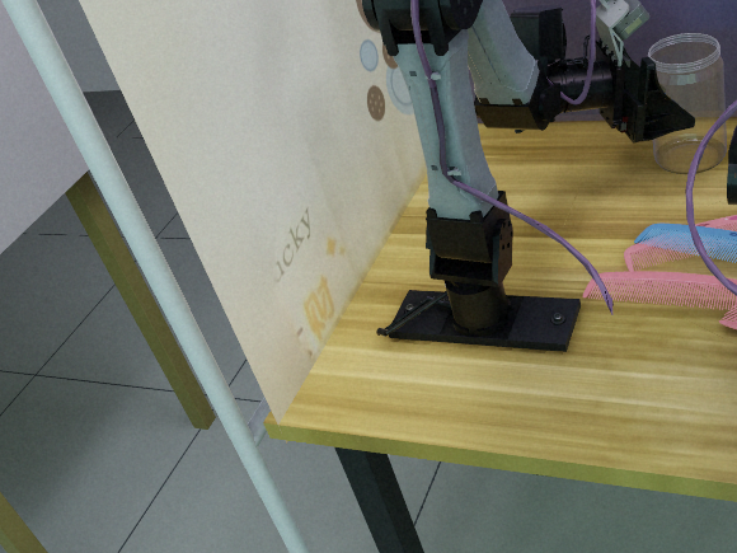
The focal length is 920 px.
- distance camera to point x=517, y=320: 1.01 meters
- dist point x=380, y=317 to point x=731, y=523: 0.88 meters
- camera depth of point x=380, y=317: 1.10 meters
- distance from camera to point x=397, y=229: 1.24 meters
